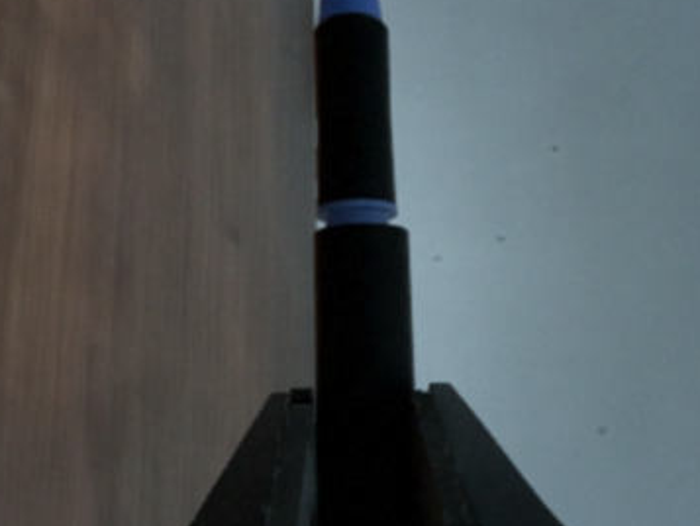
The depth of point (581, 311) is 0.49 m.
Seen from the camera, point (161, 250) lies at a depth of 0.30 m.
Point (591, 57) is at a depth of 0.52 m.
